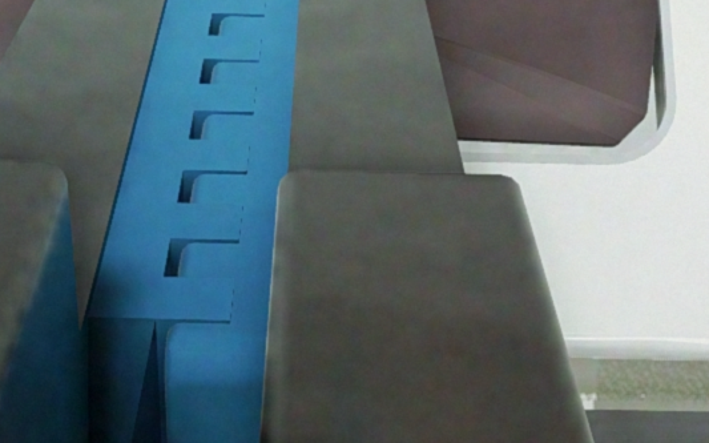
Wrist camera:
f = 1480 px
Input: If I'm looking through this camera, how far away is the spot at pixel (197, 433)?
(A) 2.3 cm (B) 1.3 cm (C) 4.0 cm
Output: (C)
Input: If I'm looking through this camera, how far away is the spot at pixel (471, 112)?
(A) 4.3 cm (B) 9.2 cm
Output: (B)
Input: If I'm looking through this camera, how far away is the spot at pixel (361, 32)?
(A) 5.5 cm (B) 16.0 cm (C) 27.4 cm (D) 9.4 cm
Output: (A)
